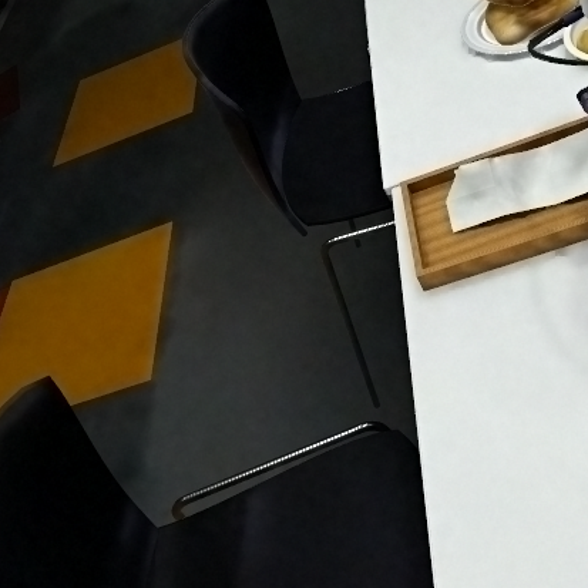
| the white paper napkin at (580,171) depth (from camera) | 86.9 cm |
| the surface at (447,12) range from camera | 123.9 cm |
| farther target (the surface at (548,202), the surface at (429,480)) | the surface at (548,202) |
